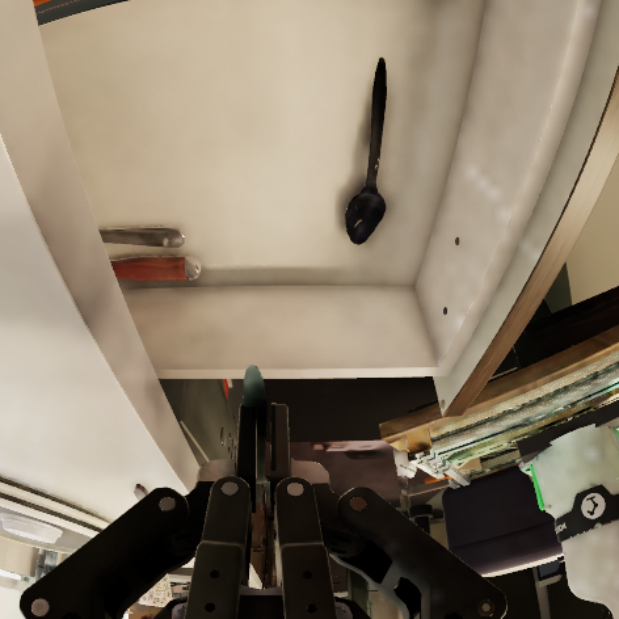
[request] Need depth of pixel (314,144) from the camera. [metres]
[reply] 0.254 metres
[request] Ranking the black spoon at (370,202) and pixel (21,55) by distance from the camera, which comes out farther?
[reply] The black spoon at (370,202)
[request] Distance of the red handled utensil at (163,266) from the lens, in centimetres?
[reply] 30.8 centimetres
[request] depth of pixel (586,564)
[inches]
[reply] 14.2 inches
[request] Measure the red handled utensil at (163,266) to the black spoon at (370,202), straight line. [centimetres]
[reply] 16.9 centimetres
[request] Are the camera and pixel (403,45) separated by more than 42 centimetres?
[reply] No
